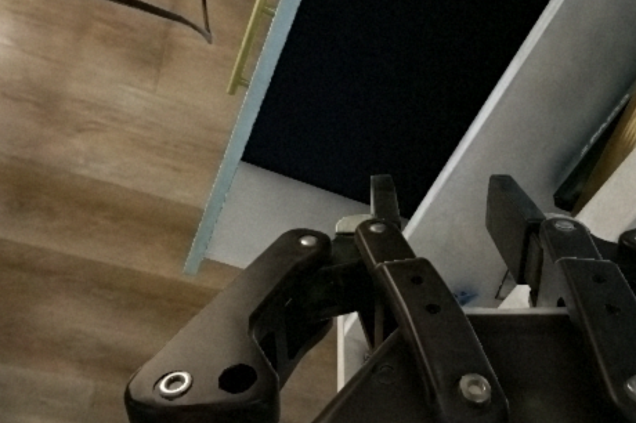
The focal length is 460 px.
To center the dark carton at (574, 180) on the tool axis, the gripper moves 7 inches right and 4 inches down.
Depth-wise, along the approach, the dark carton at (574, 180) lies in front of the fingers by 10 inches.
